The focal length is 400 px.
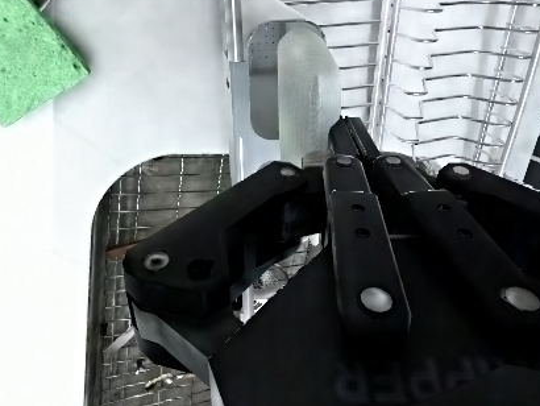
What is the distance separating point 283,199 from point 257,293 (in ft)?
0.914

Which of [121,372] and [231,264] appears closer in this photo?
[231,264]

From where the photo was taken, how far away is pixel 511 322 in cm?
7.3

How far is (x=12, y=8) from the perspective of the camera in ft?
0.773

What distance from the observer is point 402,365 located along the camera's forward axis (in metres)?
0.073

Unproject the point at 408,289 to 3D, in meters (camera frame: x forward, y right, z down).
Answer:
(0.087, 0.028, 0.016)

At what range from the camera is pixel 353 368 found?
72 millimetres

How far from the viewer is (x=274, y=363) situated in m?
0.074

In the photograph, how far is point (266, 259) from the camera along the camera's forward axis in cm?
12.3

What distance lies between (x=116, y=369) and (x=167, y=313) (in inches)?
28.44

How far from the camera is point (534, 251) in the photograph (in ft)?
0.382

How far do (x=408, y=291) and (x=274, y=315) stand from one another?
28 millimetres

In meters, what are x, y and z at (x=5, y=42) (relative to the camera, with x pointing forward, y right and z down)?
(0.243, -0.171, -0.104)

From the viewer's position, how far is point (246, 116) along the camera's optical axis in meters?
0.230

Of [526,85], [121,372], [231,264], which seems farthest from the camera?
[121,372]

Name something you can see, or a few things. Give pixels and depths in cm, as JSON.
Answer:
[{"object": "sink bottom grid", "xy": [104, 334], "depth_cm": 65.6}]

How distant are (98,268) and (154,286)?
0.571 meters
